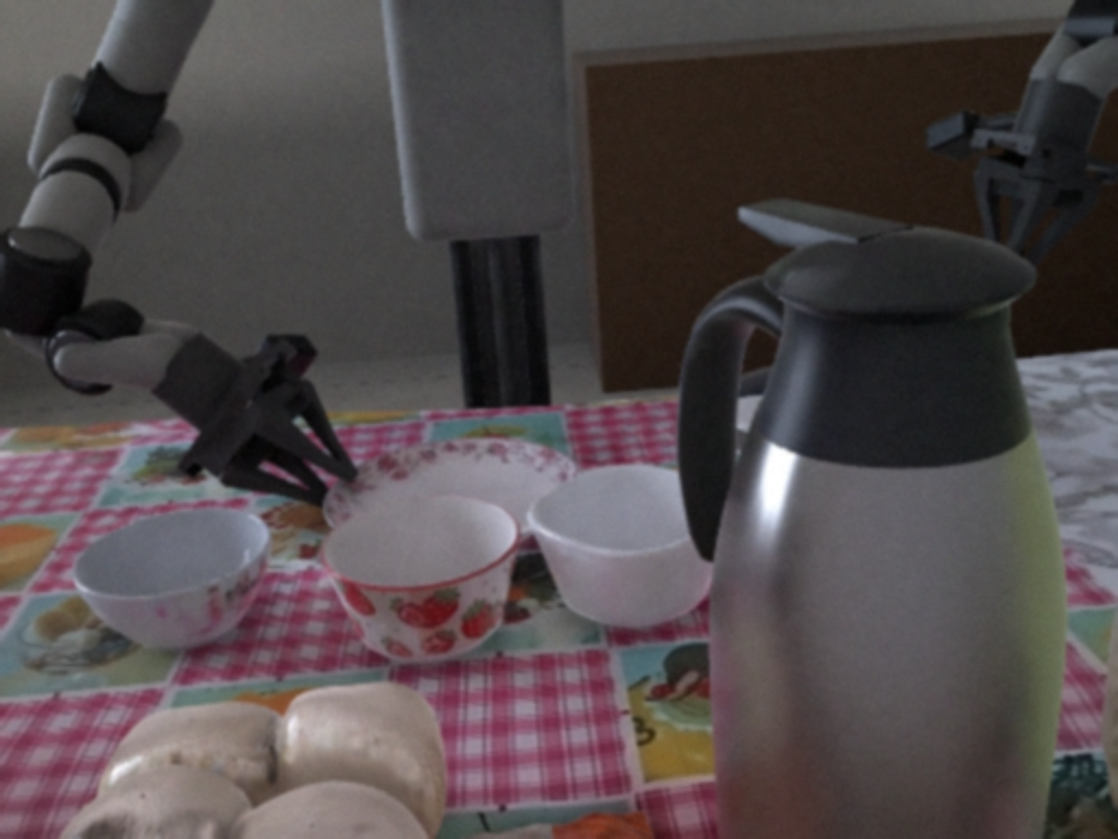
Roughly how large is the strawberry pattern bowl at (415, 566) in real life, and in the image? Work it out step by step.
True size ≈ 9.9 cm
Opposite edges: (330, 580), (510, 580)
Apparent size = 510 - 330 = 180 px
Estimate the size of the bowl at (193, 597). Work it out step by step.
True size ≈ 10.3 cm
Opposite edges: (89, 606), (270, 554)
Apparent size = sqrt((270 - 89)^2 + (606 - 554)^2) = 188 px
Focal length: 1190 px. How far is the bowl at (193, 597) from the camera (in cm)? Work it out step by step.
Distance = focal length * true size / apparent size = 1190 * 10.3 / 188 = 65.2 cm
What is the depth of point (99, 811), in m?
0.463
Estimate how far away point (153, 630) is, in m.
0.676
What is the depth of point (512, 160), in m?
1.156
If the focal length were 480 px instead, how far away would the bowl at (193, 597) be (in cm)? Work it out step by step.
Distance = focal length * true size / apparent size = 480 * 10.3 / 188 = 26.3 cm
